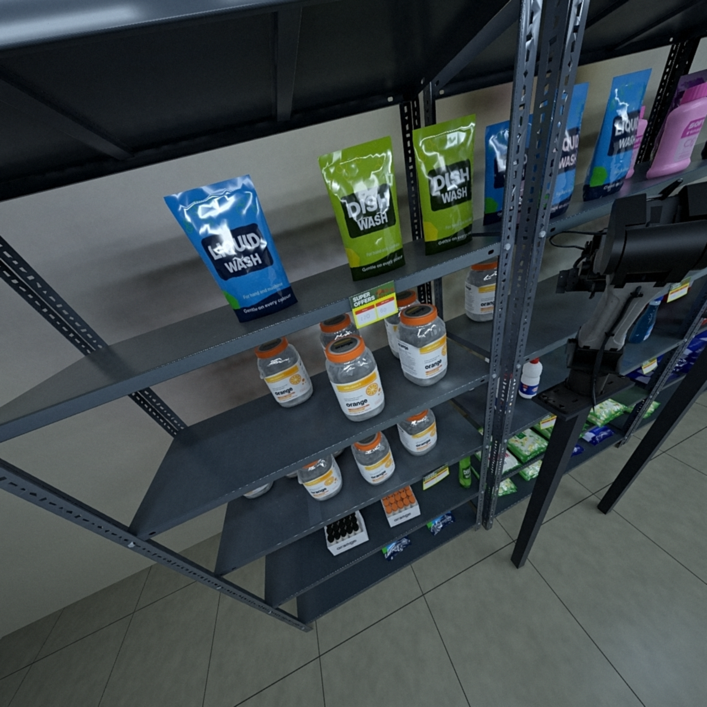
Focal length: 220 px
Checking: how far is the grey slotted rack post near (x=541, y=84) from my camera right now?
406 mm

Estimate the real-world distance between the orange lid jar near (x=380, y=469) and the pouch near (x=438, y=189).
863 mm

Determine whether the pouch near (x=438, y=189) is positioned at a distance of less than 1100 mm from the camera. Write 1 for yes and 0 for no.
1

